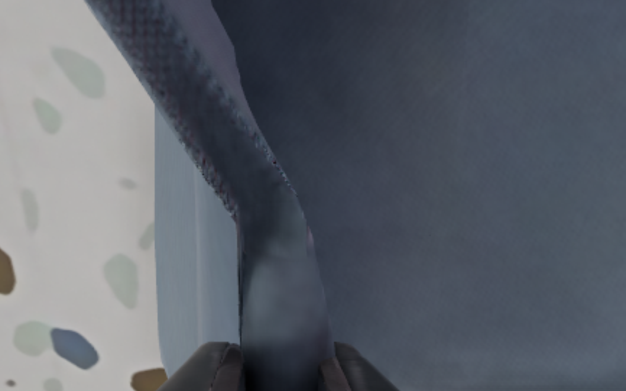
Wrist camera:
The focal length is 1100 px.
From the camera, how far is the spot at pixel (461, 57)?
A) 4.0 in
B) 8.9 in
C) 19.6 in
B) 8.9 in
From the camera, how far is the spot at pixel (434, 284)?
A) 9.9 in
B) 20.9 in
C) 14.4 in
A) 9.9 in
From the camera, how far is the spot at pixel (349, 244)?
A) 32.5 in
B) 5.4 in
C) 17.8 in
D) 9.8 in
D) 9.8 in
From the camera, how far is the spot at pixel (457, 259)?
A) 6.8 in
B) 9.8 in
B) 9.8 in
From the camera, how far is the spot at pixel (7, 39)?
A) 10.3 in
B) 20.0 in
A) 10.3 in
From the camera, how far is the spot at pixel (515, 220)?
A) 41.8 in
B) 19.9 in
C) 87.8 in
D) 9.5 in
D) 9.5 in
